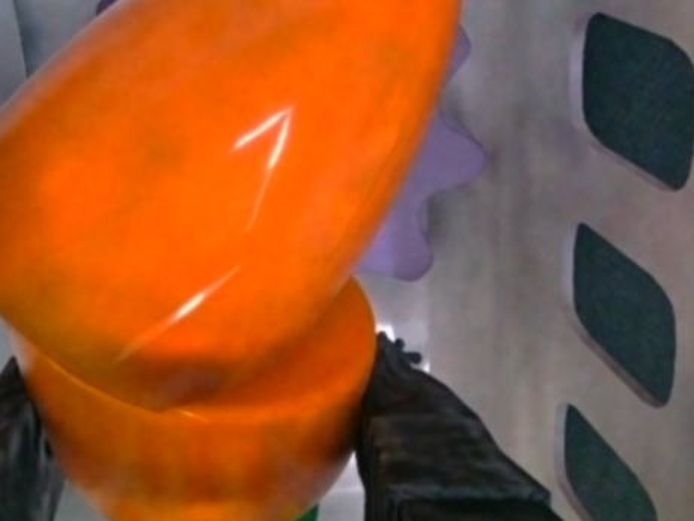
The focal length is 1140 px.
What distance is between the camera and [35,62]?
0.14 m

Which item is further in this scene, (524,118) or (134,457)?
(524,118)

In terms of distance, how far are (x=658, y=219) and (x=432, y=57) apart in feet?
0.12

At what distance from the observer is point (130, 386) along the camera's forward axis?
0.09m

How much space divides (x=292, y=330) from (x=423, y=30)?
0.090 feet

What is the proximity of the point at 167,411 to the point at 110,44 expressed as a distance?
0.03 m

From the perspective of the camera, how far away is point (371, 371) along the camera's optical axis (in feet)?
0.36

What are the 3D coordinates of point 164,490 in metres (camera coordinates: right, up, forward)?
(-0.017, -0.021, 0.103)

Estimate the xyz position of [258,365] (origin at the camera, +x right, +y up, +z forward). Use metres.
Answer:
(-0.008, -0.009, 0.098)

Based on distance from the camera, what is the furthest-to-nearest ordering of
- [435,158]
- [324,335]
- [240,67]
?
1. [435,158]
2. [324,335]
3. [240,67]

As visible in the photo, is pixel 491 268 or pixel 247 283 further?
pixel 491 268

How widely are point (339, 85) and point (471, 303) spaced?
8.1 cm

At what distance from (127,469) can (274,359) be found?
0.02 meters

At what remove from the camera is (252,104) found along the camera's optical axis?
87 millimetres

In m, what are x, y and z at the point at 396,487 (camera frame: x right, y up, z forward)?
(0.004, -0.018, 0.090)

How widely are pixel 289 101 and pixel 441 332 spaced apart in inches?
3.33

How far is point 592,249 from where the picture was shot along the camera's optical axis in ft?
0.56

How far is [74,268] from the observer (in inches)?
3.48

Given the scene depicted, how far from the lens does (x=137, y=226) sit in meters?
0.09

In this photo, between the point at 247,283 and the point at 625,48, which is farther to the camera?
the point at 625,48

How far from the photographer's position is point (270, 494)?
0.11 metres

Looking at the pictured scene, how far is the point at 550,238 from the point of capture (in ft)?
0.48

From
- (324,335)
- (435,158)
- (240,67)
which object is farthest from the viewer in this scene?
(435,158)
